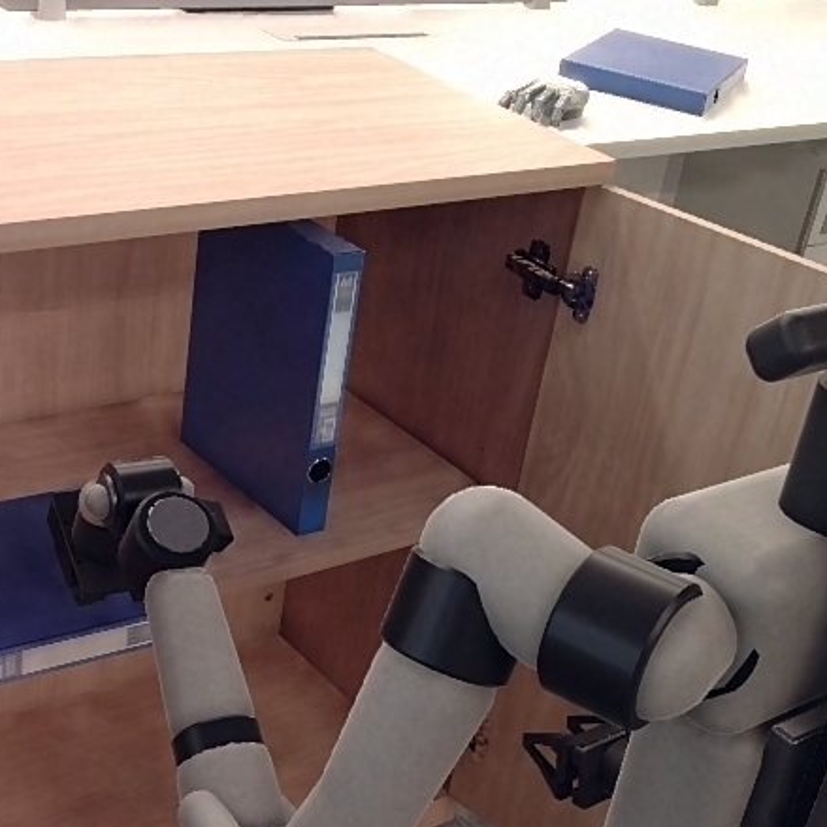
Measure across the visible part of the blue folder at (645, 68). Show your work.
Real span ≈ 26.5 cm
Edges: (575, 52), (732, 89)
Span in the image = √((732 − 575)² + (89 − 52)²) = 161 px
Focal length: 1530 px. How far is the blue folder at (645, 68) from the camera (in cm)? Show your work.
Distance from the camera = focal length × real span ÷ span in the image = 1530 × 26.5 ÷ 161 = 251.8 cm
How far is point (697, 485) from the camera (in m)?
1.565
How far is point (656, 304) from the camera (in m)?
1.534
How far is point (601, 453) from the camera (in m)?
1.635
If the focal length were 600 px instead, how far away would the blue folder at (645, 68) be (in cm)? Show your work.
Distance from the camera = focal length × real span ÷ span in the image = 600 × 26.5 ÷ 161 = 98.8 cm
